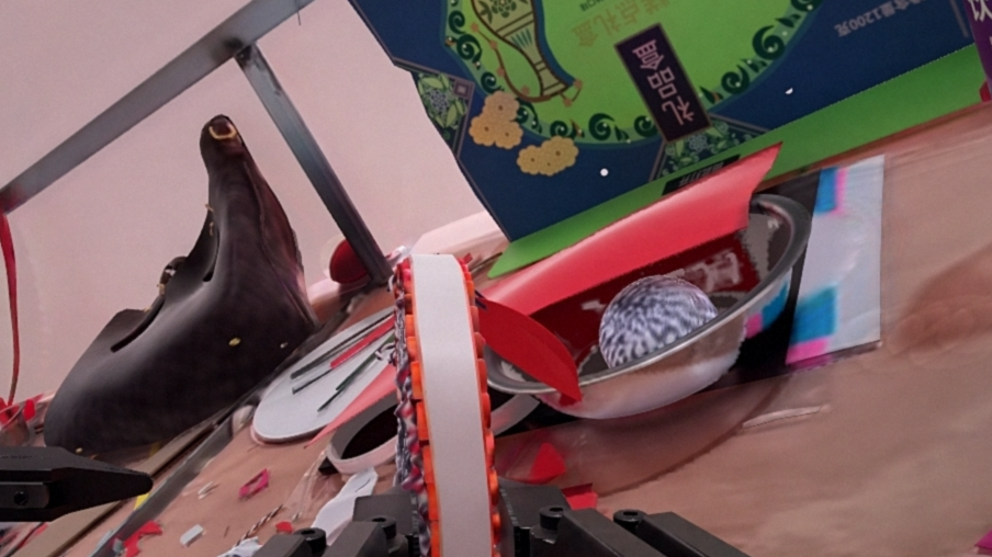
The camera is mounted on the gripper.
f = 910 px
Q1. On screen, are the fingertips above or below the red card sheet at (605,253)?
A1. below

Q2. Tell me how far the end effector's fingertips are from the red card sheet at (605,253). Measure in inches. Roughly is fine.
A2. 11 inches

